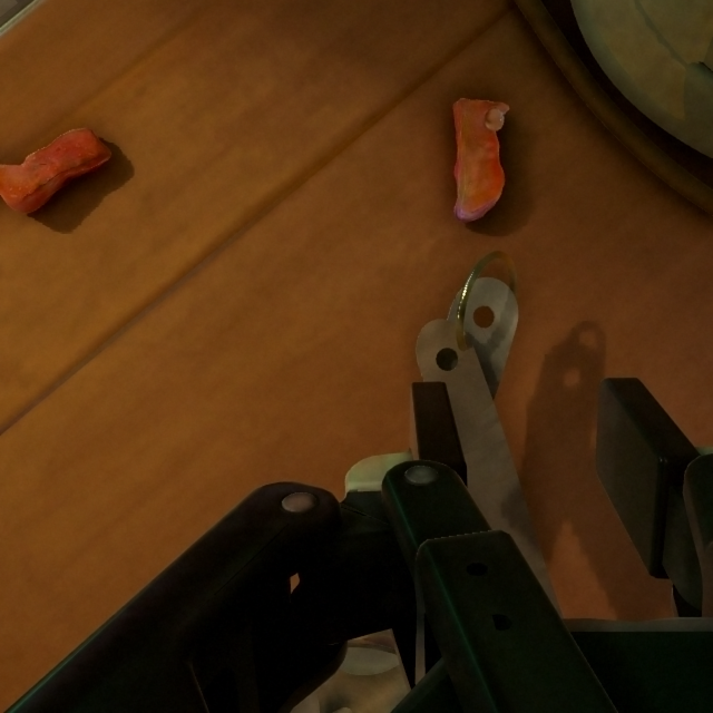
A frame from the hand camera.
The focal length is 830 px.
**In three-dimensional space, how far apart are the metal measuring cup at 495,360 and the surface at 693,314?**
2.8 inches

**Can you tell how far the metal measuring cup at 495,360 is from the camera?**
8.1 inches

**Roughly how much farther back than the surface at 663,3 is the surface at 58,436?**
1.7 inches

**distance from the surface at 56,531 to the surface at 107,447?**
1.0 inches

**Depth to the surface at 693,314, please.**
9.3 inches

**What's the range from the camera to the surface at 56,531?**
8.9 inches

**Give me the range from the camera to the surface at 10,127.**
8.9 inches

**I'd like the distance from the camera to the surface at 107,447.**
8.9 inches

